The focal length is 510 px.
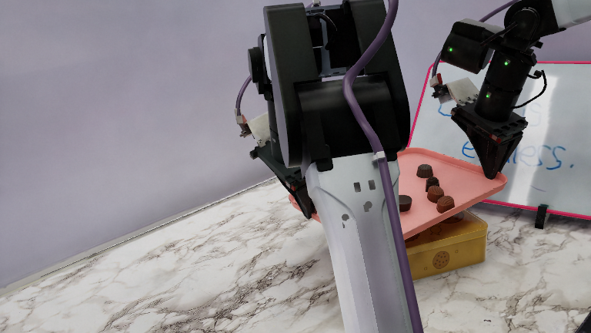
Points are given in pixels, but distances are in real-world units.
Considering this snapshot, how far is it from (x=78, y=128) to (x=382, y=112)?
2.327 feet

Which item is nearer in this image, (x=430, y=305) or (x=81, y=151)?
(x=430, y=305)

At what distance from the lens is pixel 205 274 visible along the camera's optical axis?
84.6 cm

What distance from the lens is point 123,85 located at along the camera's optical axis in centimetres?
94.5

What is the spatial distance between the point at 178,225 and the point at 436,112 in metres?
0.585

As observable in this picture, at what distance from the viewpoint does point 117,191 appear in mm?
982

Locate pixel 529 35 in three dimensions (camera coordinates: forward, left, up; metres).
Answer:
(0.685, -0.317, 0.177)

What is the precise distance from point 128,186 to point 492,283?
2.234 ft

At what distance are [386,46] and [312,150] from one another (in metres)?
0.098

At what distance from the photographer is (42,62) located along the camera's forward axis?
0.844 m

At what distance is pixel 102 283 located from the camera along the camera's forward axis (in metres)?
0.850

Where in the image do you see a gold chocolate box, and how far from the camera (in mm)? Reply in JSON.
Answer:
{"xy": [454, 257], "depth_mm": 785}

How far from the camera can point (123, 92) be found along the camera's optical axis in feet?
3.112

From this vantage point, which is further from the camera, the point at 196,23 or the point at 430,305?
the point at 196,23

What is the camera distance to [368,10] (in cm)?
38.0

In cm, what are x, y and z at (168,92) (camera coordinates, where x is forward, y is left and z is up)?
(101.2, 25.3, 14.8)

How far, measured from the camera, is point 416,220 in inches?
28.94

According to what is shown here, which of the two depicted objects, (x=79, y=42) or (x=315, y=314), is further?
(x=79, y=42)
